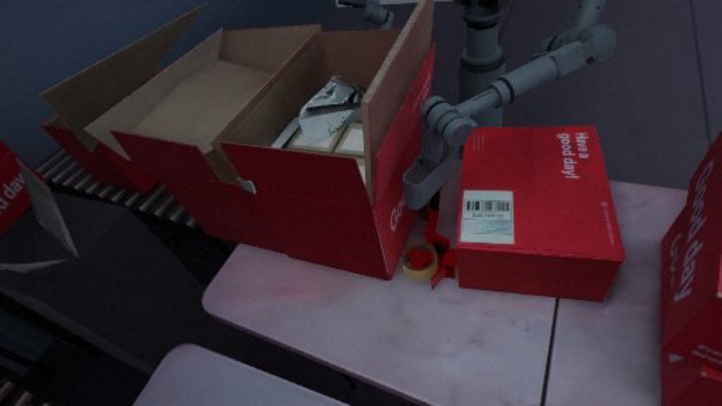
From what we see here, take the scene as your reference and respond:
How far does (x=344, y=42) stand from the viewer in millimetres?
1025

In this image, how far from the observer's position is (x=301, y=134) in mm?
1010

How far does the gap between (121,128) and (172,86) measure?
7.41 inches

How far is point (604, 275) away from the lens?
0.80m

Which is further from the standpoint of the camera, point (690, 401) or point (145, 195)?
point (145, 195)

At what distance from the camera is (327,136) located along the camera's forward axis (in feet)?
3.20

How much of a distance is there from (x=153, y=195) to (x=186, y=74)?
55.7cm

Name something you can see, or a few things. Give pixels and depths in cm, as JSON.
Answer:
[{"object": "red tape dispenser", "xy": [433, 258], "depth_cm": 98.0}, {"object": "red cardboard box", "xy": [545, 240], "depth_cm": 80.4}]

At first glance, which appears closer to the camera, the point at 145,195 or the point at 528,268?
the point at 528,268

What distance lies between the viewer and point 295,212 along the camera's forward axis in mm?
922

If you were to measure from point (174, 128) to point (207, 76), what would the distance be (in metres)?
0.25

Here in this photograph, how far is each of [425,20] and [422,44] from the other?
1.92 inches

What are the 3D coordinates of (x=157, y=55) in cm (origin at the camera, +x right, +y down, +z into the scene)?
(-65.3, -47.2, 125.1)

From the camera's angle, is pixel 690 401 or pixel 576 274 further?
pixel 576 274

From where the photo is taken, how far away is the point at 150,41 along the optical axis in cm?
110.8

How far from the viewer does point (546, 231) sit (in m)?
0.82

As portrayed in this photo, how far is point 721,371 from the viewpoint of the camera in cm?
58.8

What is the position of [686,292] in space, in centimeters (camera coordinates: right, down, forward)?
(50.5, 13.9, 60.7)
